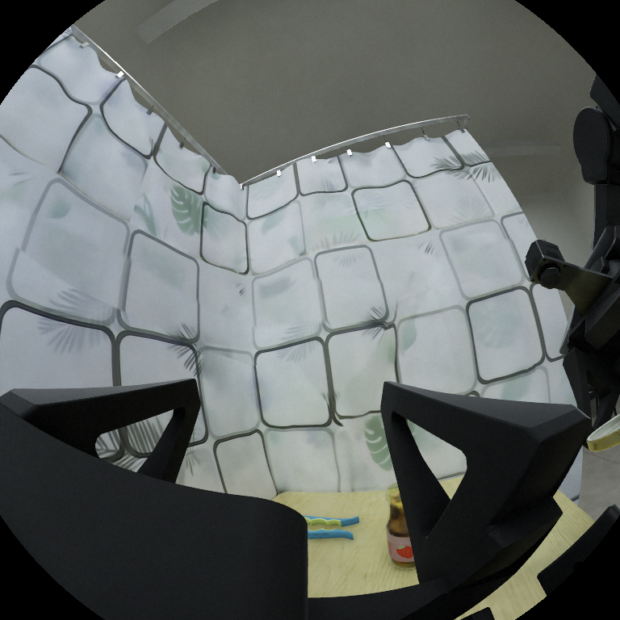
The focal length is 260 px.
Not the pixel distance, the real one: how far is the surface at (x=596, y=263) from the surface at (x=577, y=396)?
A) 5.8 cm
B) 11.9 cm
C) 2.8 cm
=> B
I'm wondering how far the surface at (x=338, y=57) is from the surface at (x=205, y=127).
A) 41.0 cm
B) 64.2 cm
C) 100.8 cm
D) 26.1 cm
=> C
How far from the camera would you say the surface at (x=577, y=396) is?
A) 10.1 cm
B) 6.5 cm
=> A
Please determine how far apart the surface at (x=178, y=90) and the surface at (x=351, y=41) are.
A) 53.5 cm
B) 12.8 cm
C) 26.2 cm
D) 109.2 cm
=> D
How far away from the viewer does the surface at (x=338, y=57) sit?
A) 54.3 cm
B) 101.2 cm
=> B
How far is the surface at (x=390, y=55) from where the picture was taken?
A) 176.5 cm
B) 97.7 cm
=> B
